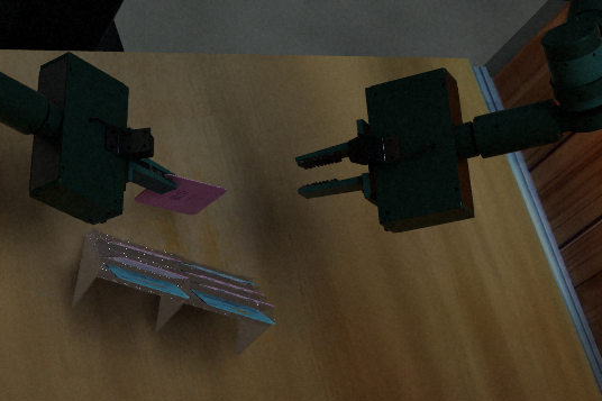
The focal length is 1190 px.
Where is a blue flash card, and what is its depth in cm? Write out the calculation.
Location: (166, 286)
Opposite edges: (110, 269), (184, 292)
Size in the image = √((184 − 110)² + (292 − 269)²) = 77 px
Real size ≈ 8.1 cm
Distance from the camera = focal length × real size / size in the image = 1190 × 8.1 / 77 = 125.2 cm
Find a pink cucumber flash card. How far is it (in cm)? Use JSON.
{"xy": [195, 193], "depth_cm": 132.9}
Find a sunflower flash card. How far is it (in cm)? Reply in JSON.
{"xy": [235, 306], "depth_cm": 127.8}
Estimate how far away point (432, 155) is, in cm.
119.7
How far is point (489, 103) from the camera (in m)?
1.780
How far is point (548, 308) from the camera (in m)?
1.610
